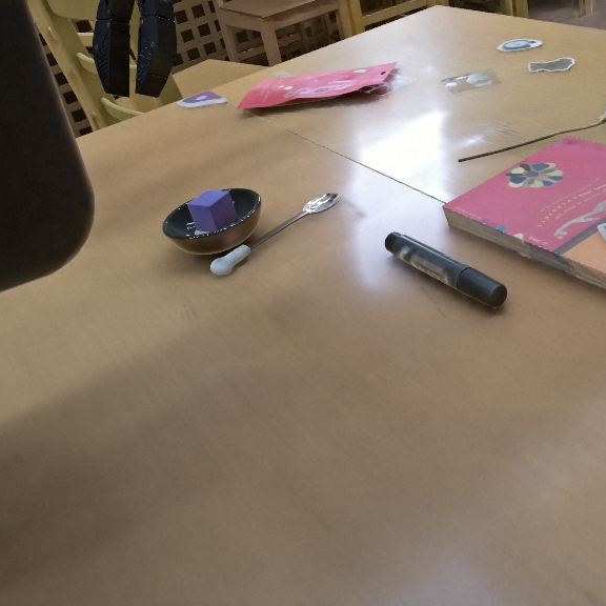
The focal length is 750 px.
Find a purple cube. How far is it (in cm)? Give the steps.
Location: (206, 213)
Edges: (192, 216), (232, 203)
Apparent size = √((232 - 192)² + (216 - 203)²) = 42 px
Actual size ≈ 3.9 cm
Depth = focal length × actual size / apparent size = 750 × 3.9 / 42 = 69.6 cm
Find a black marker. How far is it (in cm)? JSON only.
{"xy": [442, 266], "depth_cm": 56.2}
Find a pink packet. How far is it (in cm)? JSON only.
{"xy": [346, 80], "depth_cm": 100.2}
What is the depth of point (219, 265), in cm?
65.3
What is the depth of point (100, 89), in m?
1.688
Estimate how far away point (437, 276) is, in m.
0.568
